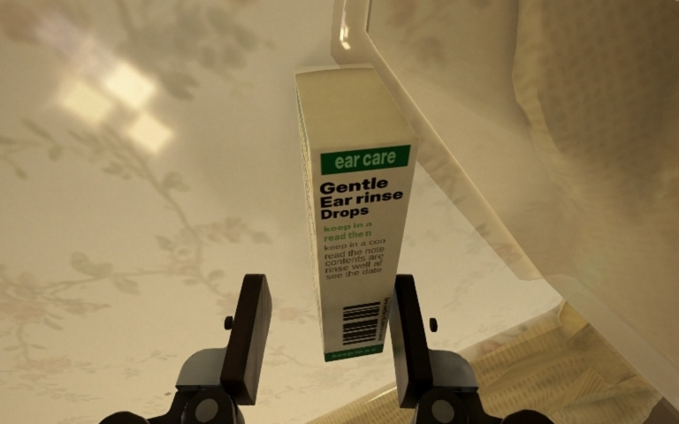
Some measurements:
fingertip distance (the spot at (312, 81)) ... 7.0 cm
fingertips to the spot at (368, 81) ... 7.0 cm
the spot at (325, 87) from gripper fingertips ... 6.9 cm
